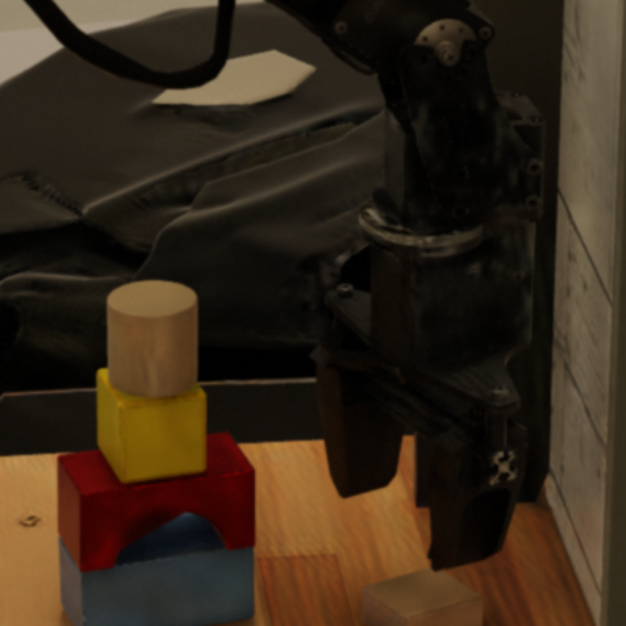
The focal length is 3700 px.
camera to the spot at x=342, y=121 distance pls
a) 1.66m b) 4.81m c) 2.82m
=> a)
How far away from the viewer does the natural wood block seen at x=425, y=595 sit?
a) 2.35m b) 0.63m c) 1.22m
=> c)
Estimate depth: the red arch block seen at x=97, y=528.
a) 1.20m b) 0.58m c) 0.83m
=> a)
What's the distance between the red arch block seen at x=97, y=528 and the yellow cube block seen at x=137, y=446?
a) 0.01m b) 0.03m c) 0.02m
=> b)
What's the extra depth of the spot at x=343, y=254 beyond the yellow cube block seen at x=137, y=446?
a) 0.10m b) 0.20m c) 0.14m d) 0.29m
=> d)
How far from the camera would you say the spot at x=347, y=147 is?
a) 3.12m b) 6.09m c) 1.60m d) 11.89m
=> c)
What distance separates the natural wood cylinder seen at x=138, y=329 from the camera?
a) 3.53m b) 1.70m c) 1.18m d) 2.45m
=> c)
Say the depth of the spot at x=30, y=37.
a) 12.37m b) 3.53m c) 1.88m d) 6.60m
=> c)
